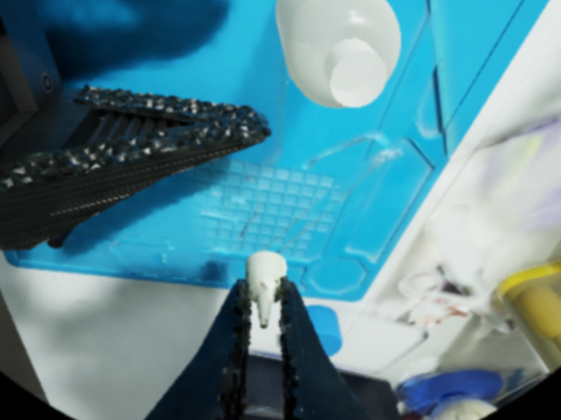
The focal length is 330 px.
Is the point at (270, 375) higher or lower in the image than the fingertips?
Lower
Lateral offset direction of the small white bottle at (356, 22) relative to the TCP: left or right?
Right
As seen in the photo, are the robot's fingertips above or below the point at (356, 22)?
Below
